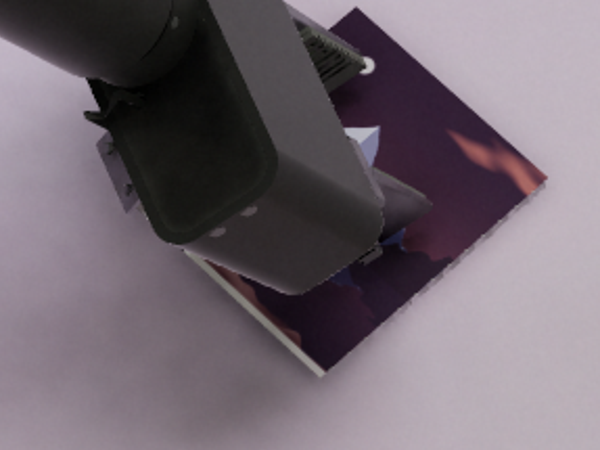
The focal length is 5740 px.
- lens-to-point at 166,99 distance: 1.73 meters
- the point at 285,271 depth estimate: 1.75 meters
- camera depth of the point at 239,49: 1.73 meters
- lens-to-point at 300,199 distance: 1.72 meters
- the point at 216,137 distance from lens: 1.72 meters
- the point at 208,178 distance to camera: 1.71 meters
